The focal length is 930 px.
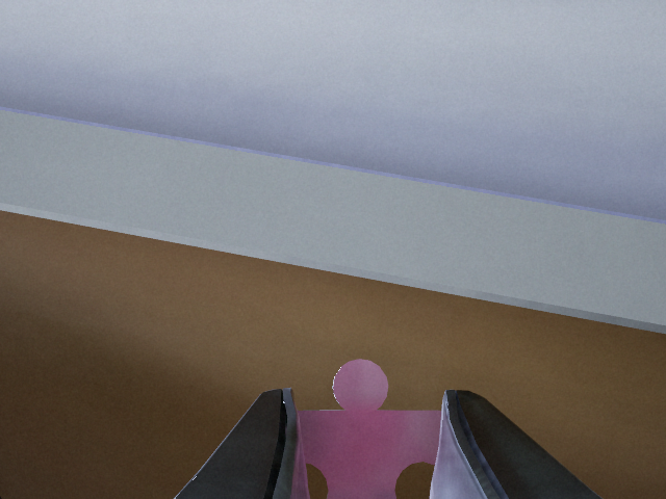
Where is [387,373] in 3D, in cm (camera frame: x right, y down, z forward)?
(0.8, 1.8, 13.3)

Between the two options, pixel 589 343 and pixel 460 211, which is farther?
pixel 589 343

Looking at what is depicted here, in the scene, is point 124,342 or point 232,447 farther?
point 124,342

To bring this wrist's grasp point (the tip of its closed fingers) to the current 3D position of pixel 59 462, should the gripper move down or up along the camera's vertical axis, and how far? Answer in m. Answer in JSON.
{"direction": "down", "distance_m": 0.024}

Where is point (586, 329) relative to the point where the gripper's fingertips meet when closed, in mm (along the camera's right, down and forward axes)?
(28, -11, 13)

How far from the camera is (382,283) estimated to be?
11.4 centimetres

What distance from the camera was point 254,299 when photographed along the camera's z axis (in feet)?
0.407

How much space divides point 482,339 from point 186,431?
68 millimetres

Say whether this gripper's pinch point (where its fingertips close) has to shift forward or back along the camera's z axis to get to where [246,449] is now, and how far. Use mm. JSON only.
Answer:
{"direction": "back", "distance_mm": 21}

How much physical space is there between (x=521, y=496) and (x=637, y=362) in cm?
5.2

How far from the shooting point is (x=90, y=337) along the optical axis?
0.472ft

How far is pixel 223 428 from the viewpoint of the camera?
16.1 cm

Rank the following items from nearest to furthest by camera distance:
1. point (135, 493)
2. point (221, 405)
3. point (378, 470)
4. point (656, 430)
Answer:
1. point (378, 470)
2. point (656, 430)
3. point (221, 405)
4. point (135, 493)

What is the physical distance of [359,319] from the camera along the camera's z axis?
122 mm

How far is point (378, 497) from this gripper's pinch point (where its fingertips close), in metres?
0.006

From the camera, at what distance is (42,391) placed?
0.542ft

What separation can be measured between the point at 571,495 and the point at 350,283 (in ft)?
0.163

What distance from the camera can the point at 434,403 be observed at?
0.450ft

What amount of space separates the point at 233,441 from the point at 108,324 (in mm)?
63

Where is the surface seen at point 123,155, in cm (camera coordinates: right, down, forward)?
(-2.2, -1.0, 9.7)

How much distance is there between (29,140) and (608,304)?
0.200 feet

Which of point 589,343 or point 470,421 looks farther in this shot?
point 589,343

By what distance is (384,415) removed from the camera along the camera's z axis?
0.102m

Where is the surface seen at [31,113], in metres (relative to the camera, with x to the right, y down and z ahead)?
(-0.034, -0.015, 0.102)

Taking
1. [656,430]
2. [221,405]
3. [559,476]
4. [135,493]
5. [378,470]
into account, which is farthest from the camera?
[135,493]

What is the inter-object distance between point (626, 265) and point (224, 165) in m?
0.041

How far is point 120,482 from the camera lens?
195 mm
